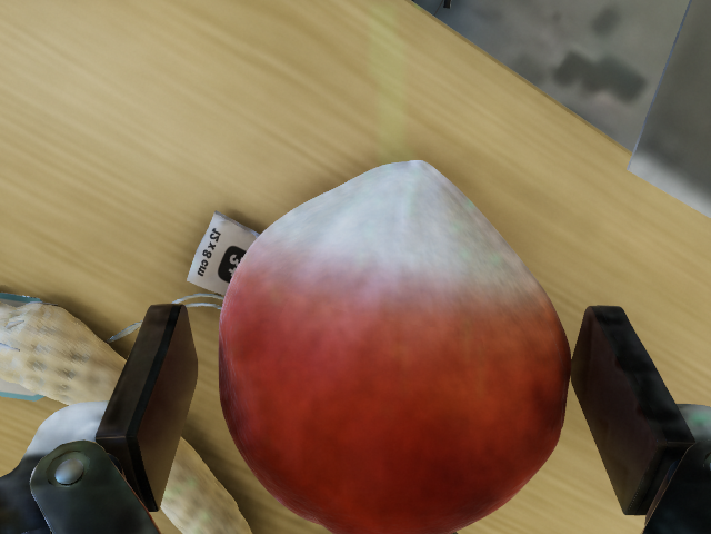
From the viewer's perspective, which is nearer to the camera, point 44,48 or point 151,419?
point 151,419

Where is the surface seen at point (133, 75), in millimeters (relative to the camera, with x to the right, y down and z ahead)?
(-55, -47, 154)

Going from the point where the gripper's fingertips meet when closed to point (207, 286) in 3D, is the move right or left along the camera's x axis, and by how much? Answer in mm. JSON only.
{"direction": "left", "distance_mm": 46}

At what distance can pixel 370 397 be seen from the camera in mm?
106

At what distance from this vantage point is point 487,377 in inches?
4.38

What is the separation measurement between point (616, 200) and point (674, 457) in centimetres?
8.1

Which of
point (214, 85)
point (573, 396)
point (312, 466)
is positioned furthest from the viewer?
point (573, 396)

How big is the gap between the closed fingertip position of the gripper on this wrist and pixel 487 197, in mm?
42

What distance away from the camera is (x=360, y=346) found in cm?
10.8

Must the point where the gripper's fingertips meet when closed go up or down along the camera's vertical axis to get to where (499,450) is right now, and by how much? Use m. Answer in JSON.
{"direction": "down", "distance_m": 0.026}

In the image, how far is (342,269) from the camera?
11.5 centimetres

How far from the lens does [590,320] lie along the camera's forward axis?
0.130 meters

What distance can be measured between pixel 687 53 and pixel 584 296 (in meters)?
0.071

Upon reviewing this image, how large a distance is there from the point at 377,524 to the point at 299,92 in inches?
3.99

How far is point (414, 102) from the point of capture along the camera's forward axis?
0.157m

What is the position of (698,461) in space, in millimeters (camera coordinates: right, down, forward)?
(53, 30, 97)

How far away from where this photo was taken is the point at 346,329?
109mm

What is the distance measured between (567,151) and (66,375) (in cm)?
14.3

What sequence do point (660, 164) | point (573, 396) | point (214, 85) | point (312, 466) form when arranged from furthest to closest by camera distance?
point (573, 396)
point (214, 85)
point (660, 164)
point (312, 466)

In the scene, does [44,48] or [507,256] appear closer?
[507,256]

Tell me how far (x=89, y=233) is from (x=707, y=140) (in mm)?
152

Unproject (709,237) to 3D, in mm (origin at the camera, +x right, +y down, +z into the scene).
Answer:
(97, -8, 171)

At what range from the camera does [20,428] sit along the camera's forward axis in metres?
0.190

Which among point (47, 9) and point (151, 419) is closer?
point (151, 419)

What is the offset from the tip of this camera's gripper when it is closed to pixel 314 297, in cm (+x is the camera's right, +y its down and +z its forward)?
(-1.4, -0.2, -3.7)

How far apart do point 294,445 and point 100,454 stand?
32mm

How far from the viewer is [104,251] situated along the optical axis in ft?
0.559
